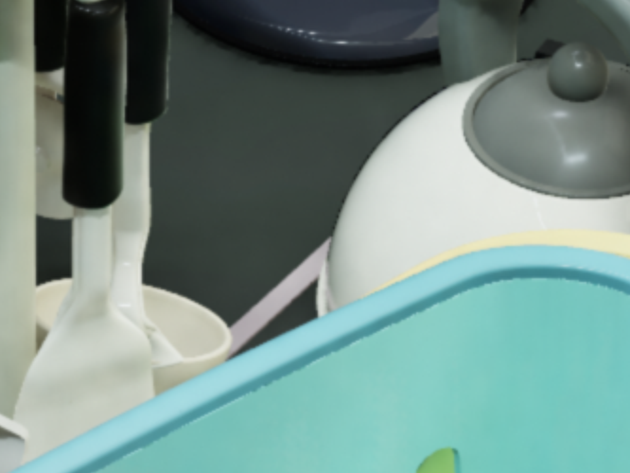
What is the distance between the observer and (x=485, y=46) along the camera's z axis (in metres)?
1.28

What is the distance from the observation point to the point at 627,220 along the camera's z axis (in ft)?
4.07

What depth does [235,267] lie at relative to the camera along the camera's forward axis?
1325mm

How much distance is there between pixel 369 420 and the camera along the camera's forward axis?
3.657ft

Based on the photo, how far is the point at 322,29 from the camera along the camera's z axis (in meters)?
1.39

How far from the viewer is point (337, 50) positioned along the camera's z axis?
139.2 centimetres

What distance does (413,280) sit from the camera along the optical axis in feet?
3.66

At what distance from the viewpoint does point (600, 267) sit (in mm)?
1122

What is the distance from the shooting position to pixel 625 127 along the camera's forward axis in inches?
49.20
